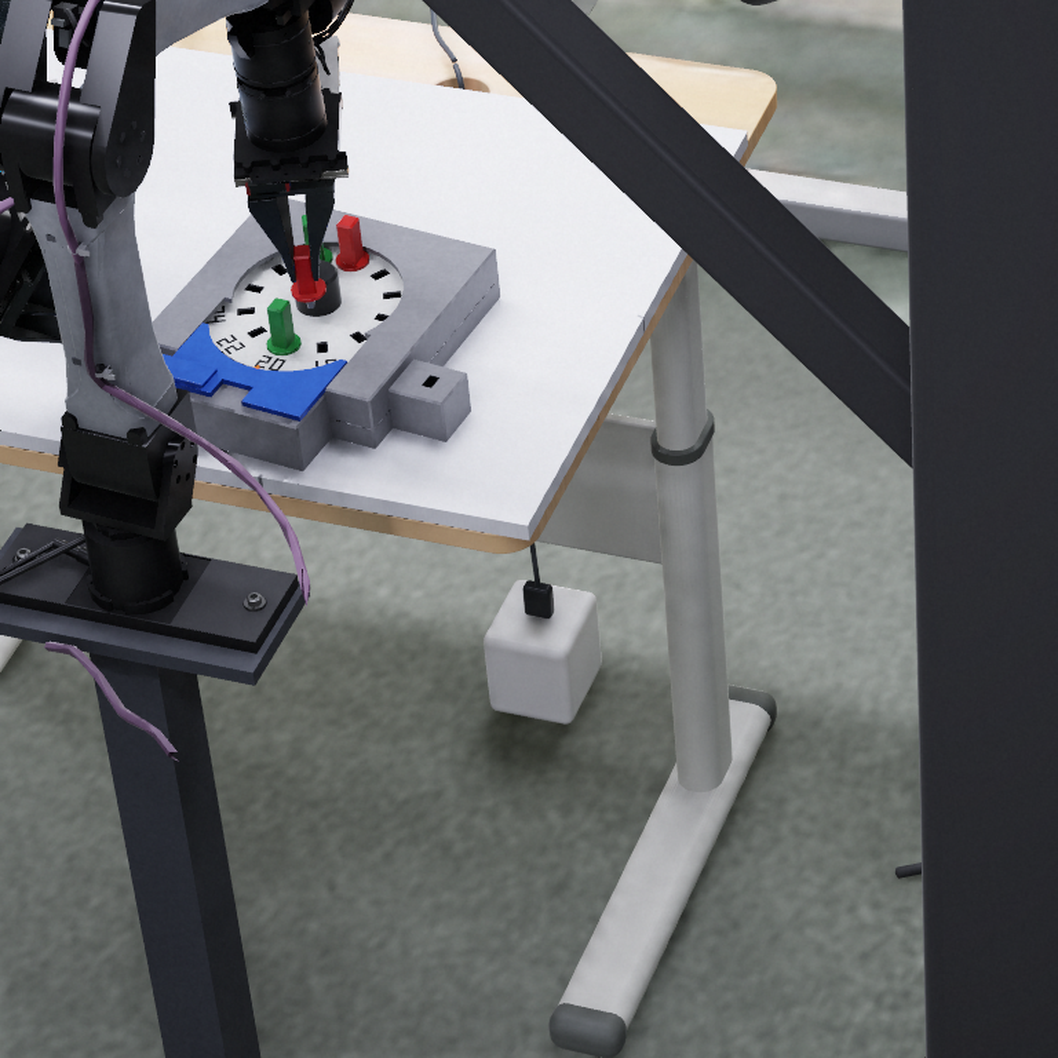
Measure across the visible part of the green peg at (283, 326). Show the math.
Actual size ≈ 4.2 cm
Endpoints: (283, 299), (283, 355)
Size in the image = 355 − 299 = 56 px
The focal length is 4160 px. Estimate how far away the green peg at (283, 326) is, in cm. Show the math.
Depth = focal length × actual size ÷ size in the image = 4160 × 4.2 ÷ 56 = 312.0 cm
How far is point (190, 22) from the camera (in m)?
2.712
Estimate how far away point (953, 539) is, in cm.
163.3
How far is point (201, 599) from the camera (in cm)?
285.7
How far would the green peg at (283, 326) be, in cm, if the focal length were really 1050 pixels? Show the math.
Depth = focal length × actual size ÷ size in the image = 1050 × 4.2 ÷ 56 = 78.8 cm
